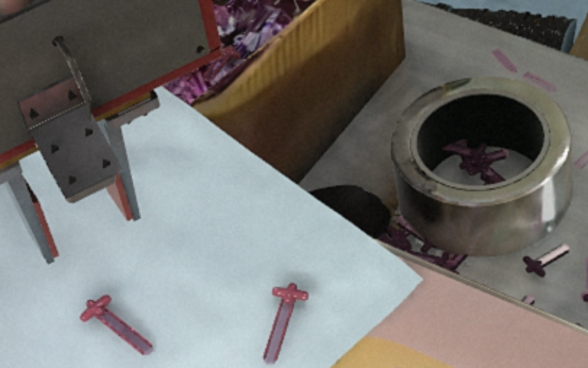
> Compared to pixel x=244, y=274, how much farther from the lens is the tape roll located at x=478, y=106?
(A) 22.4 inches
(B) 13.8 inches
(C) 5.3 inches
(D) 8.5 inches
D
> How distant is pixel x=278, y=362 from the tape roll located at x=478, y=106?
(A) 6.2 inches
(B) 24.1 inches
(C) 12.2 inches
C
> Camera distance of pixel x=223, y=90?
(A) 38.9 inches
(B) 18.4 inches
A
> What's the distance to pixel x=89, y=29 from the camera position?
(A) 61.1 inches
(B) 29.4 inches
B
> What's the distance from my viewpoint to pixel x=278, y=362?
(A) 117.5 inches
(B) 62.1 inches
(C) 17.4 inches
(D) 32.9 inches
D
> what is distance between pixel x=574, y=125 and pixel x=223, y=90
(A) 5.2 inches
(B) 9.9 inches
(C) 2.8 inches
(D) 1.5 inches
B
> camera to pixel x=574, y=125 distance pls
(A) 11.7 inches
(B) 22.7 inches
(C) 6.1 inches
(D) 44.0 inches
D
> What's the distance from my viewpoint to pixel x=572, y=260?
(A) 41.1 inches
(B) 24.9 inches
A
